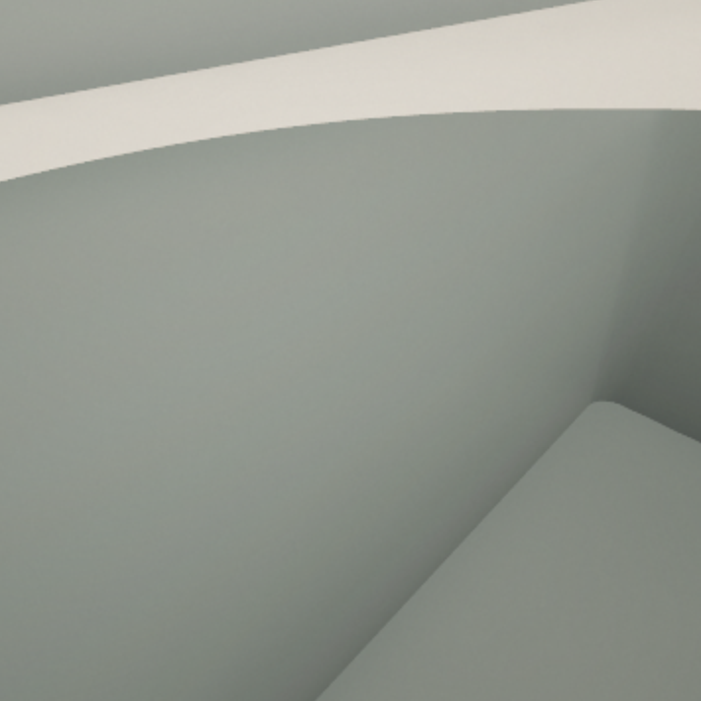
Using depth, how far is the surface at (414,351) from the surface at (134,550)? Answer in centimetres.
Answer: 5.6cm
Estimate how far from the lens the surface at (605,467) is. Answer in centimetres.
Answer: 15.4cm
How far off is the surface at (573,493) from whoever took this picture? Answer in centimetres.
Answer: 14.6cm
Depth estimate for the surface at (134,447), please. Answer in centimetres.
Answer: 4.7cm
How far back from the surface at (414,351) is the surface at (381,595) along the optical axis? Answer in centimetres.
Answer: 2.7cm
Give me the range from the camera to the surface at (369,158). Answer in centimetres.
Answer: 5.7cm
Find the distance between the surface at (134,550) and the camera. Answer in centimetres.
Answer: 5.2cm
